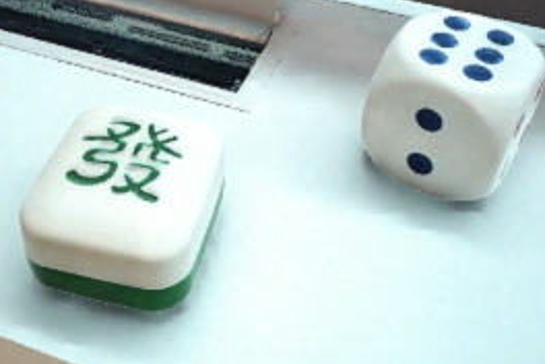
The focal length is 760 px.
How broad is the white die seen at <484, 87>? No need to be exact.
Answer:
I'd put it at 9 centimeters.
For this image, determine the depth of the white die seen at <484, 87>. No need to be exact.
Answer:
Its depth is about 40 centimeters.
